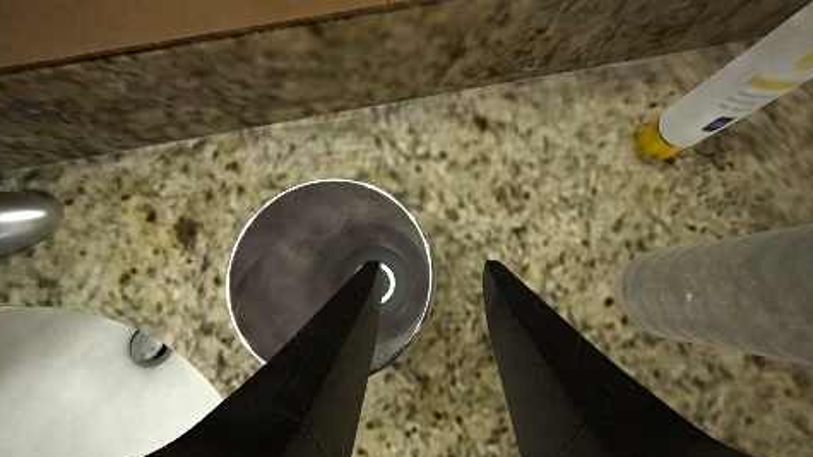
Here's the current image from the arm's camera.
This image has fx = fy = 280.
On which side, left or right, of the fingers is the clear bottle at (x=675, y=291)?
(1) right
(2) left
(1)
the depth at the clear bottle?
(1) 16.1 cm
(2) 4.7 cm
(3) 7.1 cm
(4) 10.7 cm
(1)
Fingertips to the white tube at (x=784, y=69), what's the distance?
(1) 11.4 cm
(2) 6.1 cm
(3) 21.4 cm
(3)
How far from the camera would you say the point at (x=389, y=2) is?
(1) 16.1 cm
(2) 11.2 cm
(1)
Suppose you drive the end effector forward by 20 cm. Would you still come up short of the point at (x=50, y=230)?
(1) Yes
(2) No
(2)
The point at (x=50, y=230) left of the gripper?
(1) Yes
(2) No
(1)
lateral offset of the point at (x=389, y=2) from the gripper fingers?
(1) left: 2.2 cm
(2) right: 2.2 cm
(1)
